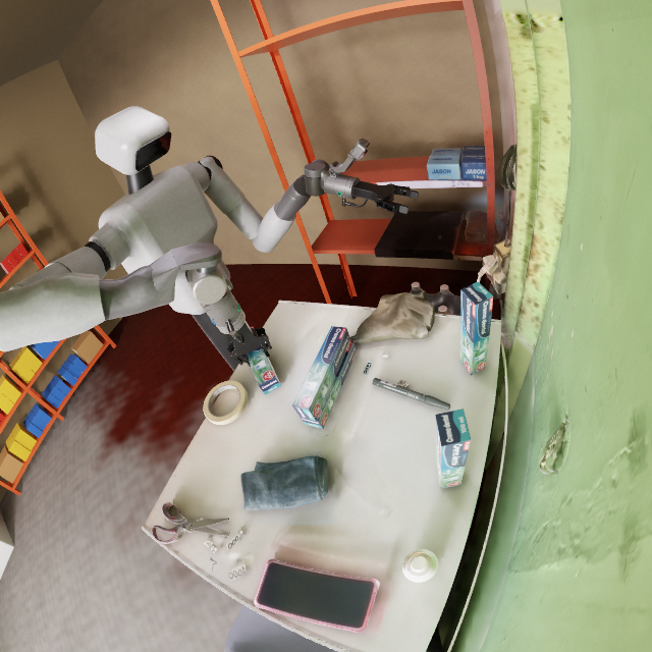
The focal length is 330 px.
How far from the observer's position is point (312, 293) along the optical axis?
2370 millimetres

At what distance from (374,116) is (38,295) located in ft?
5.902

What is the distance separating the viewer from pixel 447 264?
2124 mm

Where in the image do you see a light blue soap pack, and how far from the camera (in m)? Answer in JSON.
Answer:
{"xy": [437, 165], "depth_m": 1.055}

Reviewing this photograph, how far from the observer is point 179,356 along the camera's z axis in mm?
2315

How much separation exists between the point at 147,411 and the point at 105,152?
1.927 m

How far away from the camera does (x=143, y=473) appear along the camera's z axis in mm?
1647

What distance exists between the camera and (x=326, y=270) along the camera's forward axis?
2527 millimetres

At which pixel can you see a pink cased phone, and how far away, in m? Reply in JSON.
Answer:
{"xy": [328, 597], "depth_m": 0.345}

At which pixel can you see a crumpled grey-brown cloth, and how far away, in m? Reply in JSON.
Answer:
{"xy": [420, 315], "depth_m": 0.637}

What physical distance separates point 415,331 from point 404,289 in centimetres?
155.1

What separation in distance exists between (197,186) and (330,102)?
1.293m

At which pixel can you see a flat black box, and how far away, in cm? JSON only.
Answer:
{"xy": [435, 242], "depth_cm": 132.3}

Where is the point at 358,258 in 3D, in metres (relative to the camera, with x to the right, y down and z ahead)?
(0.242, -0.510, 2.414)

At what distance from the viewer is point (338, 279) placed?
2.401 metres

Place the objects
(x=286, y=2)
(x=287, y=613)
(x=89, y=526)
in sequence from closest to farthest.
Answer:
(x=287, y=613) → (x=286, y=2) → (x=89, y=526)

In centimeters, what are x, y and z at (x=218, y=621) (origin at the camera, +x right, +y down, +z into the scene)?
(-48.0, 132.2, 97.5)

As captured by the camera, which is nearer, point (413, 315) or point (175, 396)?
point (413, 315)

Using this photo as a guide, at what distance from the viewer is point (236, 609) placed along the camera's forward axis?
39.93 inches

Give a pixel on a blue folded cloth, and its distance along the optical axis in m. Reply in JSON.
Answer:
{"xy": [305, 472], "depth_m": 0.487}

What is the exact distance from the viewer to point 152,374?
89.04 inches

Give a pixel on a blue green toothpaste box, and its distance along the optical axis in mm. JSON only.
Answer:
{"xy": [265, 376], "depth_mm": 649}

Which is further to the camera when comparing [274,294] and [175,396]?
[274,294]
